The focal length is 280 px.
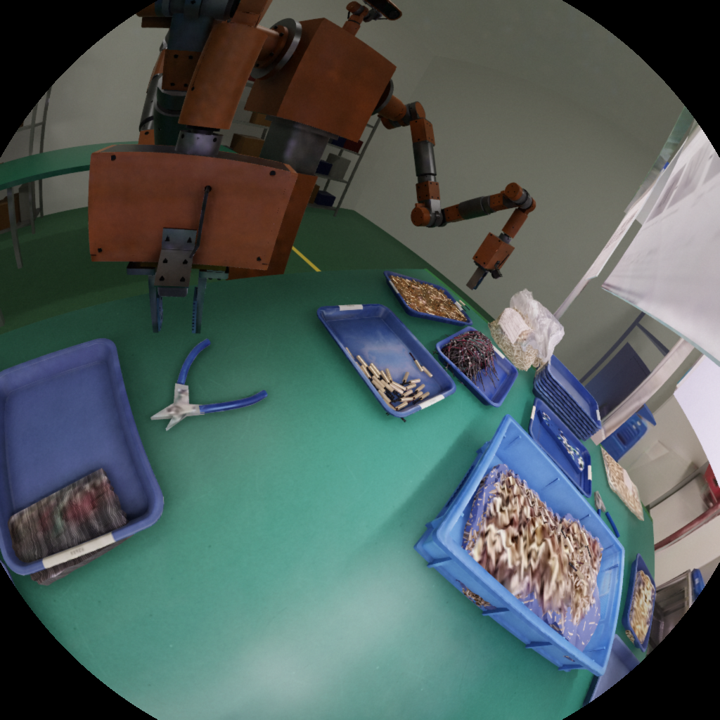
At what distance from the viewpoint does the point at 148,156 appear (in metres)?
0.115

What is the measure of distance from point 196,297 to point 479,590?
0.405 m

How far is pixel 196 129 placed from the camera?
124 millimetres

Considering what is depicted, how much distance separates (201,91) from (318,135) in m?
0.584

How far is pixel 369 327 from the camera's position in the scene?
0.498m

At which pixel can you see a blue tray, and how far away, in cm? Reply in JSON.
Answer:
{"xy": [365, 333], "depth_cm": 48.0}

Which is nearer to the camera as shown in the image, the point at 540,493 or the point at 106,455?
the point at 106,455

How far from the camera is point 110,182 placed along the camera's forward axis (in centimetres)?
11.2

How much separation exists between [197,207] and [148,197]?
39 mm

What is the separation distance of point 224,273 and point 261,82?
0.610 meters

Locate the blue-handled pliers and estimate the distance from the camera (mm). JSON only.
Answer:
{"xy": [176, 413], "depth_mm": 241}

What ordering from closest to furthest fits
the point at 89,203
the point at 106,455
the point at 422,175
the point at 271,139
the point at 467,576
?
the point at 89,203, the point at 106,455, the point at 467,576, the point at 271,139, the point at 422,175

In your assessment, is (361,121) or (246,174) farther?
(361,121)

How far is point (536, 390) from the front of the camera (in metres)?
0.596

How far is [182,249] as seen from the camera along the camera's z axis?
0.581 ft

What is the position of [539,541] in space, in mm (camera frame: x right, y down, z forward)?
(218, 221, 247)

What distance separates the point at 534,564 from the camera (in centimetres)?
22.7

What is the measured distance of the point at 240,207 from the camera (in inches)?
6.93

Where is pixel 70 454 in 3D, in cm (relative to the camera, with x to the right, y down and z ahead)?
(-27.1, 8.9, 15.6)
